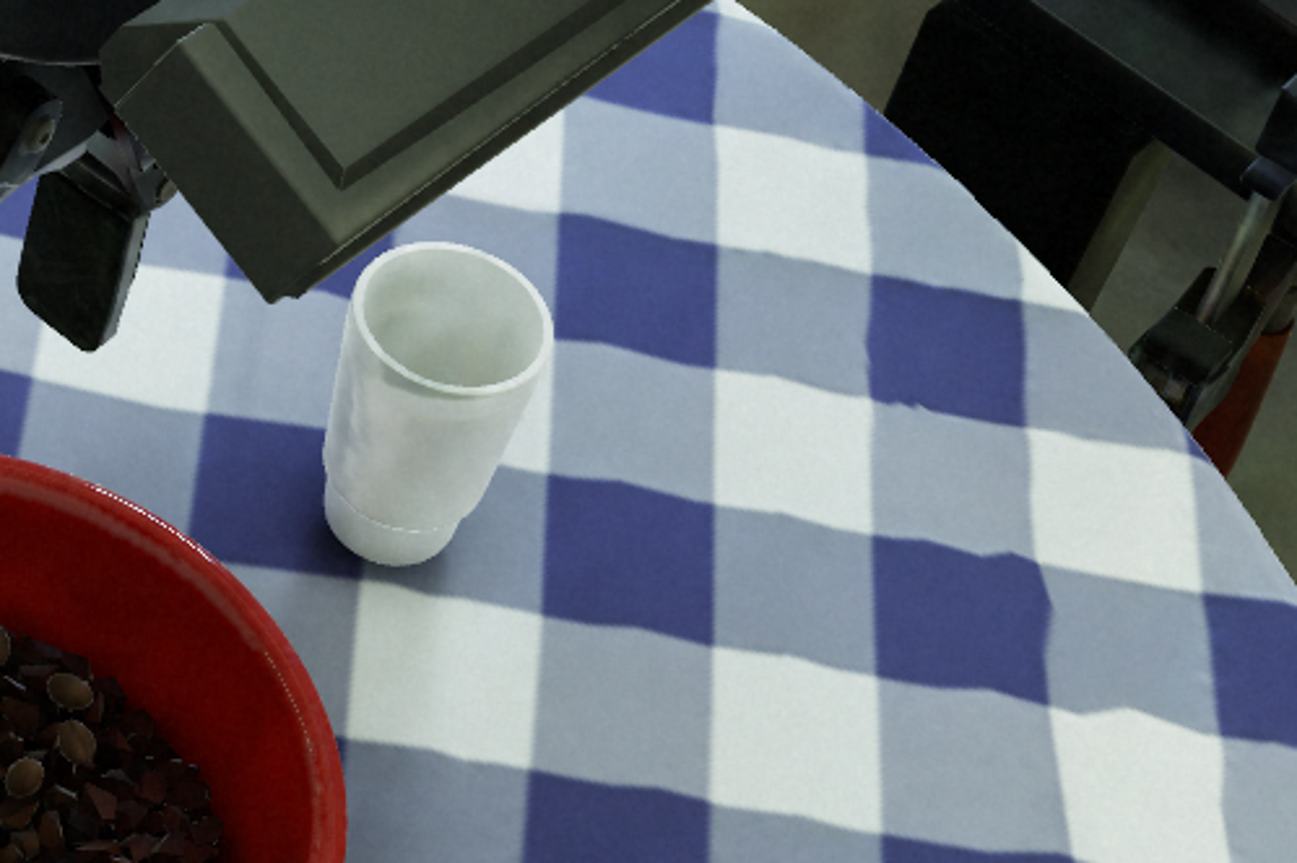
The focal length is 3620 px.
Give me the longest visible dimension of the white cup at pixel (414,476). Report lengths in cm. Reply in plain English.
close to 7.6 cm
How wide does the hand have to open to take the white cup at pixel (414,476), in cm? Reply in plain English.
Roughly 4.1 cm.
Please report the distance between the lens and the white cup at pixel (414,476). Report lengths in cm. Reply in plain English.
Maybe 79.1 cm.
